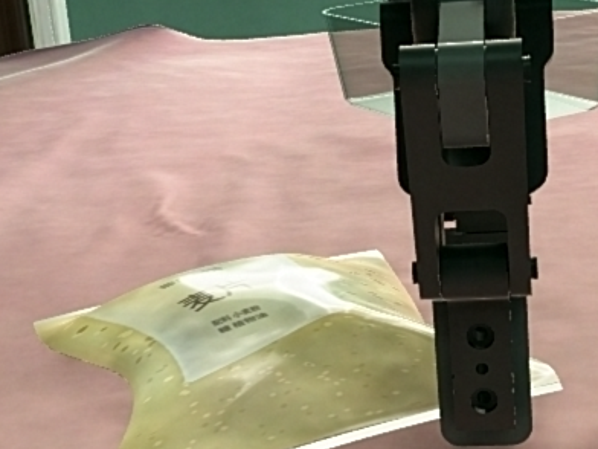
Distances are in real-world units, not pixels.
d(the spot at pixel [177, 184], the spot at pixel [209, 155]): 5.1 cm
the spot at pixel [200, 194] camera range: 61.6 cm
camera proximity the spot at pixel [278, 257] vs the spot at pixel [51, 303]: The spot at pixel [278, 257]
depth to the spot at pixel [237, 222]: 56.5 cm
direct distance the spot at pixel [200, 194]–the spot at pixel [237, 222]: 5.5 cm
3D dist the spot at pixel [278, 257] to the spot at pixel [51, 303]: 10.3 cm
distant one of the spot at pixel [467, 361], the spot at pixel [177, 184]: The spot at pixel [177, 184]
